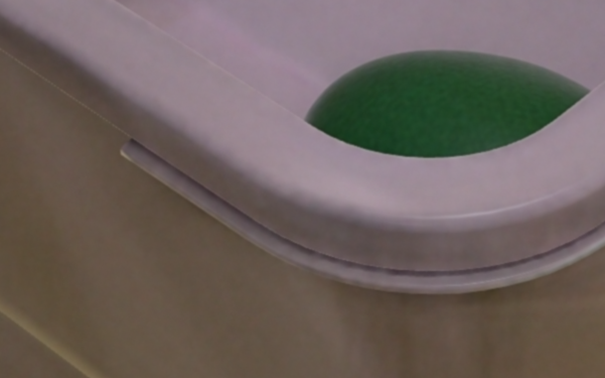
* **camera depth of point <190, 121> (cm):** 28.8
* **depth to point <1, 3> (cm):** 30.4
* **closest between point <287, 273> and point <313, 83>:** point <287, 273>
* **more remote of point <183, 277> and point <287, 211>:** point <183, 277>
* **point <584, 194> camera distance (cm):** 28.0
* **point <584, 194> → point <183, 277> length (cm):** 7.7
